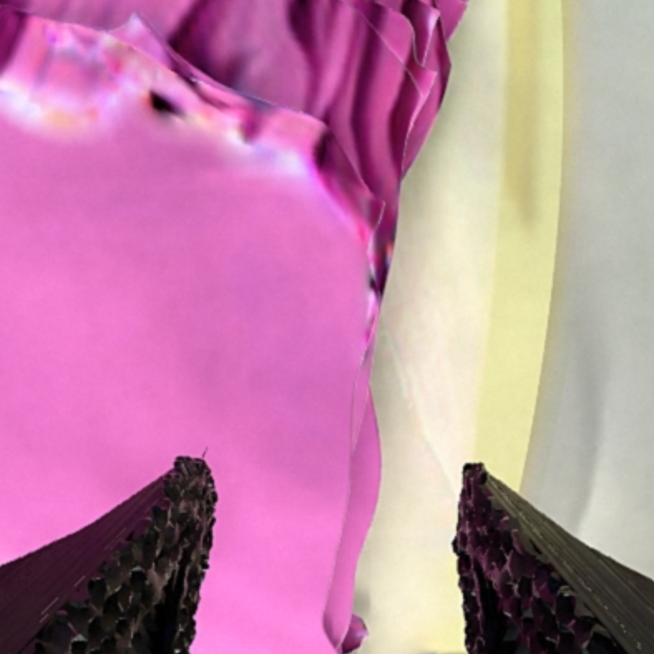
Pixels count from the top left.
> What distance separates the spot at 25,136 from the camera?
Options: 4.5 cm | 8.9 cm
8.9 cm
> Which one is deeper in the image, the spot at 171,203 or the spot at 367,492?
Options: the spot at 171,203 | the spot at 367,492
the spot at 367,492
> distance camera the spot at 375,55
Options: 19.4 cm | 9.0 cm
9.0 cm
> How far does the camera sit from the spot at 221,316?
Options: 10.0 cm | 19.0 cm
10.0 cm
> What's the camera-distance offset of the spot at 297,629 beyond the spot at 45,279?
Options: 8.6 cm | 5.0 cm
5.0 cm
